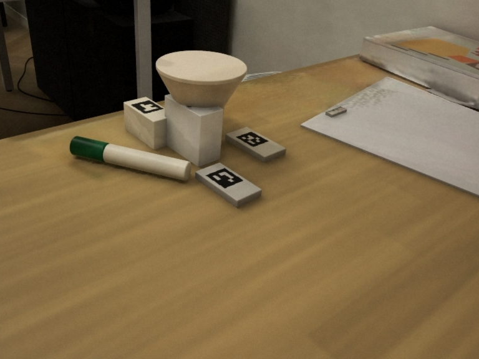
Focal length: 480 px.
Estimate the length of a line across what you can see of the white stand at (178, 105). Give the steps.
Actual span ~ 10.7 cm
Opposite edges: (167, 145), (196, 50)
Span in the image = sqrt((196 - 167)**2 + (145 - 50)**2) = 99 px
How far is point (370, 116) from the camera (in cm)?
62.9
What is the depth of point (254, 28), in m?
1.38
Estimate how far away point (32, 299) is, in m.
0.33
